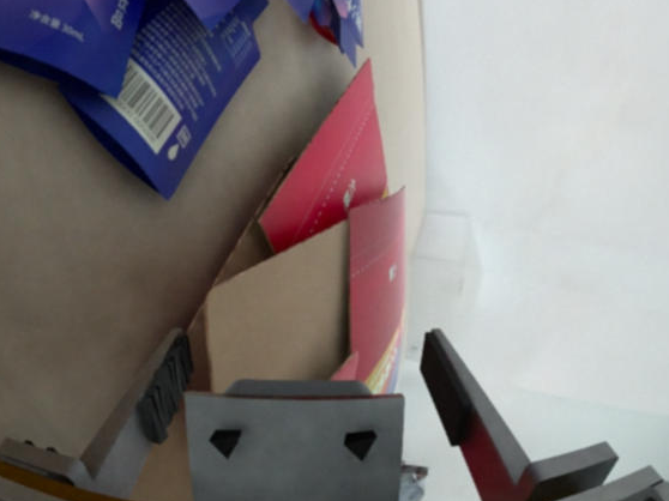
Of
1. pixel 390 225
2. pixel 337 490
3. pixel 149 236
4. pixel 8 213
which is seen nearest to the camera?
pixel 337 490

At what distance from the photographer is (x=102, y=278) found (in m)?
0.126

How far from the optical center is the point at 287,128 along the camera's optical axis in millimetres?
249

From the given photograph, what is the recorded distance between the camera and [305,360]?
0.739 ft

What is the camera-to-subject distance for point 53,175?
0.100 meters

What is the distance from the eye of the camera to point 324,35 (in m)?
0.279

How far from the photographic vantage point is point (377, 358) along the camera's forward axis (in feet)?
1.120

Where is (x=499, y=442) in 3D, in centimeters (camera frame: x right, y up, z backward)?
(4.5, -5.2, -8.8)

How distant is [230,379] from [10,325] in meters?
0.089

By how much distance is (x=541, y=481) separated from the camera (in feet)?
0.212

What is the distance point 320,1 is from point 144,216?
7.59 inches

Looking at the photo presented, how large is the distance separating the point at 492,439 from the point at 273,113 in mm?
214

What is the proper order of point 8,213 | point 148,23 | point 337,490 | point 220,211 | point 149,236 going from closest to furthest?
1. point 337,490
2. point 8,213
3. point 148,23
4. point 149,236
5. point 220,211

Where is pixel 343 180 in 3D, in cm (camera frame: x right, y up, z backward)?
(0.7, 5.5, -29.5)

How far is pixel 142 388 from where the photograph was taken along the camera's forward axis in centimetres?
10.5

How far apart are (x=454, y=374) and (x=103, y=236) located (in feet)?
0.446

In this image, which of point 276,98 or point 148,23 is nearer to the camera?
point 148,23

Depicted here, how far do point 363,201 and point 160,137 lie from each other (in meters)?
0.241

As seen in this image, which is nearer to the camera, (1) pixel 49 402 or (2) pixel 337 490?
(2) pixel 337 490

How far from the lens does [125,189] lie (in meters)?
0.132

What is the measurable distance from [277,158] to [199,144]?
0.094 m

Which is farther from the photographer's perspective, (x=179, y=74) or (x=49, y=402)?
(x=179, y=74)

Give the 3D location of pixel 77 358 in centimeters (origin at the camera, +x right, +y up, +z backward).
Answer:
(-9.6, -4.1, -11.6)
